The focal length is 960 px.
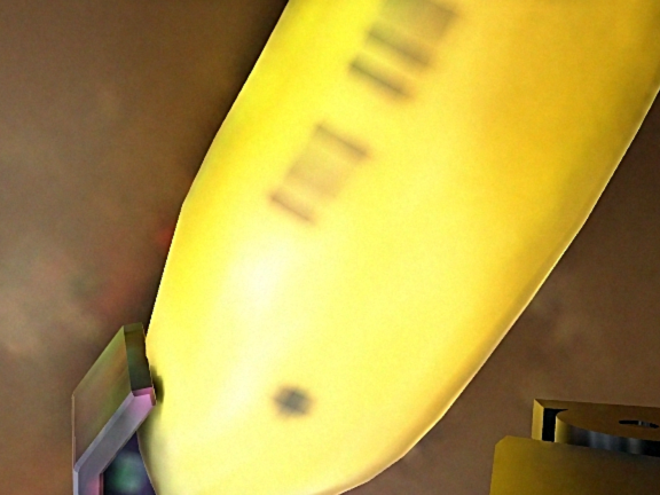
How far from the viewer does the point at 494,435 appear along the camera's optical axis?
0.19 meters

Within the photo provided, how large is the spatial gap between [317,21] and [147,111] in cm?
3.9

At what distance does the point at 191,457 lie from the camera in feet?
0.43

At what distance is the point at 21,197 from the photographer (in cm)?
14.4

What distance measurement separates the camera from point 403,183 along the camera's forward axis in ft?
0.35

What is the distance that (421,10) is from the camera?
10.6 cm

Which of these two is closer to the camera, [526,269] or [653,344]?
[526,269]

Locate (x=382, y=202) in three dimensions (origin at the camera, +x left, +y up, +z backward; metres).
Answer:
(-0.006, 0.005, -0.109)

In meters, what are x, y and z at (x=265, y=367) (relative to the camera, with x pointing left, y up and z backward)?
(0.008, -0.015, -0.120)

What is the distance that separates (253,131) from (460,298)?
0.03m

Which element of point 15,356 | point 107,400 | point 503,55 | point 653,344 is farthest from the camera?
point 653,344

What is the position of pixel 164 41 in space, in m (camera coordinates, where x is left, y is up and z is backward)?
(0.024, 0.030, -0.140)

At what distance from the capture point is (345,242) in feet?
0.37

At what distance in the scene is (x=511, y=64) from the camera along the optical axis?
0.341 feet

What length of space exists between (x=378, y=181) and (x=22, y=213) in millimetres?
64

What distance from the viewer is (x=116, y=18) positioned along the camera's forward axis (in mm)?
137

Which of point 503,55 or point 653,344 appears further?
point 653,344

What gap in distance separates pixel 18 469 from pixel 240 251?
0.07 metres

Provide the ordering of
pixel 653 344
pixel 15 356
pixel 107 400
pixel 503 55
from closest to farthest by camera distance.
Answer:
1. pixel 503 55
2. pixel 107 400
3. pixel 15 356
4. pixel 653 344

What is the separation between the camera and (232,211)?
0.390 feet

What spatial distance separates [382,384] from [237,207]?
0.03m

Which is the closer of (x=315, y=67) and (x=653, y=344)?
(x=315, y=67)

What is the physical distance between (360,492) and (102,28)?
0.10 metres
